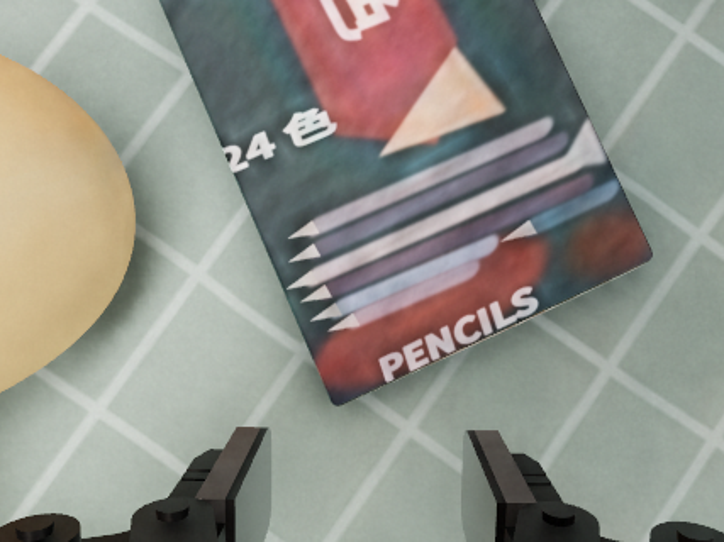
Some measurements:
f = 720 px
### Depth comparison between the point at (473, 92) and the point at (2, 336): which is farther?
A: the point at (473, 92) B: the point at (2, 336)
A: the point at (473, 92)

### Estimate how far from the lens the point at (378, 314) is.
A: 3.3 centimetres B: 18.6 centimetres C: 5.9 centimetres D: 10.5 centimetres
B: 18.6 centimetres

### checking depth order, the point at (594, 143) or the point at (61, 134) nearer the camera?
A: the point at (594, 143) B: the point at (61, 134)
B: the point at (61, 134)

### Please tell me the depth of the point at (85, 158) as seen from the camera.
A: 16.0 centimetres B: 3.4 centimetres C: 7.3 centimetres
A: 16.0 centimetres

### Estimate the distance from the camera to the point at (267, 114).
A: 19.0 centimetres B: 11.2 centimetres
A: 19.0 centimetres

